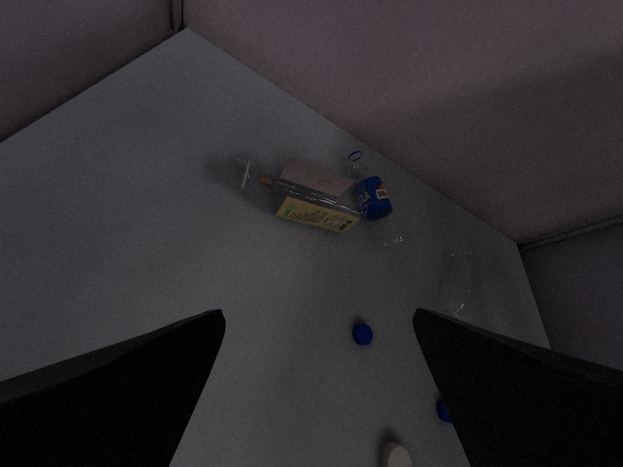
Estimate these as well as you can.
please estimate depth for the point at <213, 455>
22.2 cm
Which sits further from the lens, the clear bottle without label seen at <455, 270> or the large clear bottle seen at <302, 194>?
the clear bottle without label
How far off is the point at <40, 123> from the clear bottle without label seen at <455, 270>?
68.5 cm
Along the viewing direction, how far away is the point at <352, 280>?
38.9 cm
Which object, the point at <86, 107> or the point at <21, 318>, has more distance to the camera?
the point at <86, 107>
